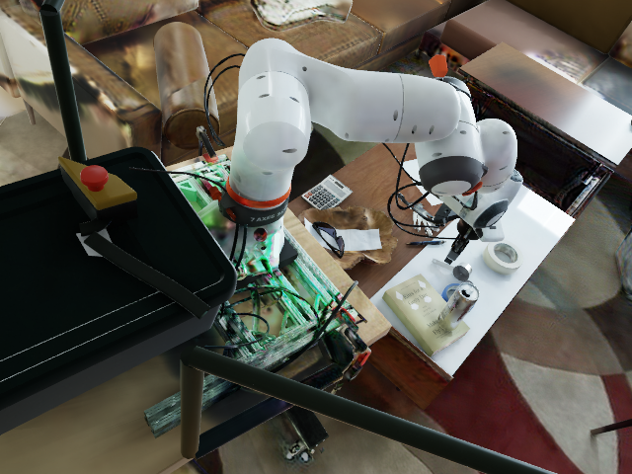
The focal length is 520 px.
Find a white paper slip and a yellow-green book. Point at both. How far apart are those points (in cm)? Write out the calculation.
White paper slip: at (357, 241), depth ~ 156.5 cm
Yellow-green book: at (422, 315), depth ~ 142.4 cm
Gap across the image ~ 25.8 cm
Depth gap = 156.5 - 142.4 = 14.1 cm
Straight-line distance = sqrt(gap across the image**2 + depth gap**2) = sqrt(25.8**2 + 14.1**2) = 29.4 cm
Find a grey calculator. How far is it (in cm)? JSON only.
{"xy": [331, 188], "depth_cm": 169.7}
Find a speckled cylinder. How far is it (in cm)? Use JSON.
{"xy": [463, 305], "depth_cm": 130.7}
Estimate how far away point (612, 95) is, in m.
2.38
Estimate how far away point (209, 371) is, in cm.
56.7
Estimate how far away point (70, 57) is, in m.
1.70
